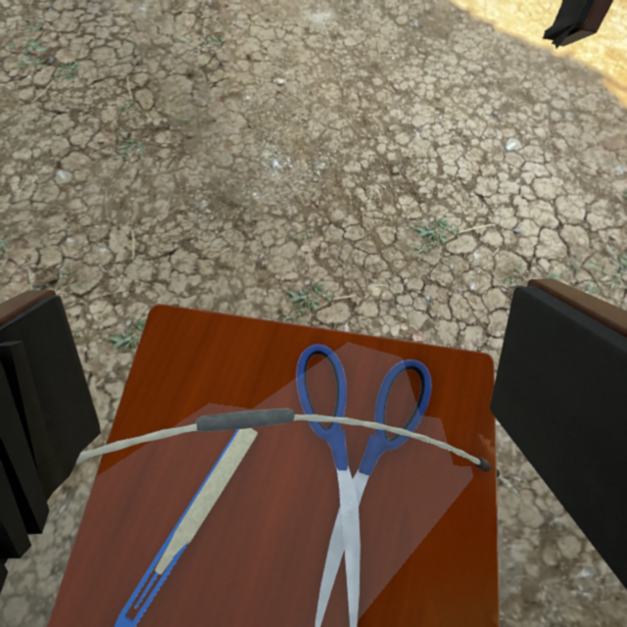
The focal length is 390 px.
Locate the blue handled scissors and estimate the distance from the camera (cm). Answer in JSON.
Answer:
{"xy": [422, 409], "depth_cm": 26.0}

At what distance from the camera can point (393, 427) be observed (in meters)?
0.199

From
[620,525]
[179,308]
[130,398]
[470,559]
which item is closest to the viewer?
[620,525]

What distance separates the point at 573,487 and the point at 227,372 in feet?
0.793

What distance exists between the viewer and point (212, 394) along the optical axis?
0.878 feet

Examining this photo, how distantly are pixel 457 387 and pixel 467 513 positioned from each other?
0.080m

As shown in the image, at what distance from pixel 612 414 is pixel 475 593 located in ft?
0.817

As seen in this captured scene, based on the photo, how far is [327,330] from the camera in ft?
0.941

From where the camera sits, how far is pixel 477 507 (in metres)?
0.247

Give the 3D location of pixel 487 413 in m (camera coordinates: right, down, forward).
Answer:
(0.120, 0.069, 0.269)

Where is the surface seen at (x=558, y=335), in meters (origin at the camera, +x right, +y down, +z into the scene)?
(0.034, 0.003, 0.054)

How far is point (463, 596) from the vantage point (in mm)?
230

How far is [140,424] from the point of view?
25.9 cm

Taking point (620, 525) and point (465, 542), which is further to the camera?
point (465, 542)

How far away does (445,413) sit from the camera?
10.54 inches

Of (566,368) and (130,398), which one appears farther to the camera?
(130,398)

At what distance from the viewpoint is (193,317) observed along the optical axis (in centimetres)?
28.7

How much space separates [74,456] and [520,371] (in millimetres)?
74
